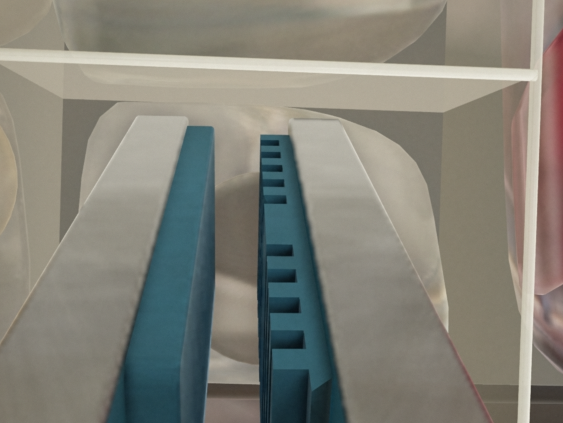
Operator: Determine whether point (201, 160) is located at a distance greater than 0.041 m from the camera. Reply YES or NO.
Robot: YES
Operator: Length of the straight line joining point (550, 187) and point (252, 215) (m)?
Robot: The Euclidean distance from point (550, 187) to point (252, 215) measures 0.034 m.
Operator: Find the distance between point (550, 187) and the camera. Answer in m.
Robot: The depth of point (550, 187) is 0.080 m.
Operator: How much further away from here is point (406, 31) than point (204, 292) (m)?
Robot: The depth of point (406, 31) minus the depth of point (204, 292) comes out to 0.021 m.
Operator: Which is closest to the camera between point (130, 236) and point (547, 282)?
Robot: When point (130, 236) and point (547, 282) are compared by distance to the camera, the closer is point (130, 236).
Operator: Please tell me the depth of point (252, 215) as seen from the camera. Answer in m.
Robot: Measured from the camera, point (252, 215) is 0.090 m away.
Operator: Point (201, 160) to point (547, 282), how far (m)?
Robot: The straight-line distance between point (201, 160) and point (547, 282) is 0.040 m.
